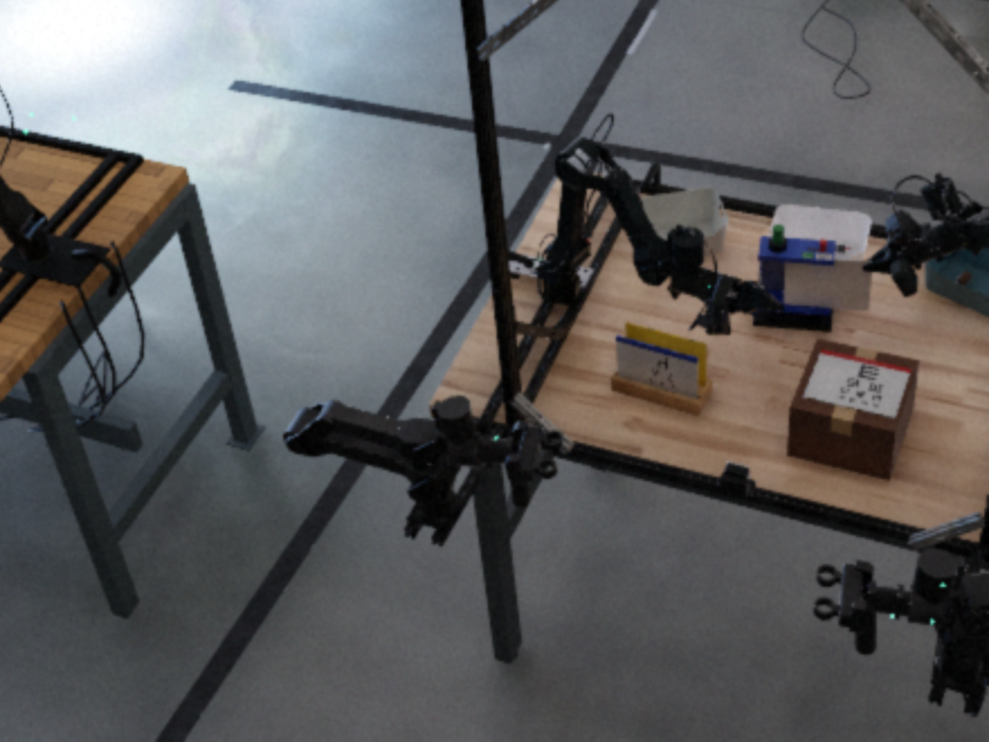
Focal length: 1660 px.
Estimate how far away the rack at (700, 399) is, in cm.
316.6
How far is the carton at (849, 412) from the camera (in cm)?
299.6
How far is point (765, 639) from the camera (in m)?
3.747
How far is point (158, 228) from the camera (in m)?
3.754
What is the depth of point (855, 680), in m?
3.643
